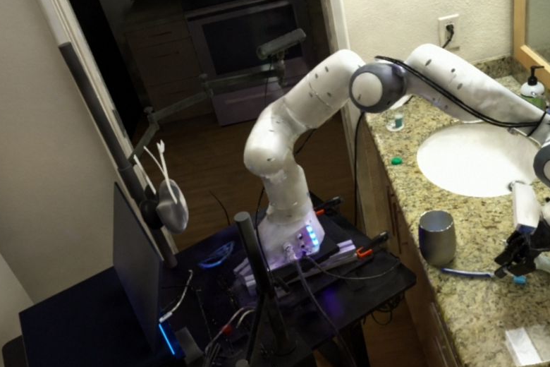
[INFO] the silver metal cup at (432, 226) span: 13cm
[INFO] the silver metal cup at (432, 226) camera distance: 137cm
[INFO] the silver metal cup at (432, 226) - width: 9cm
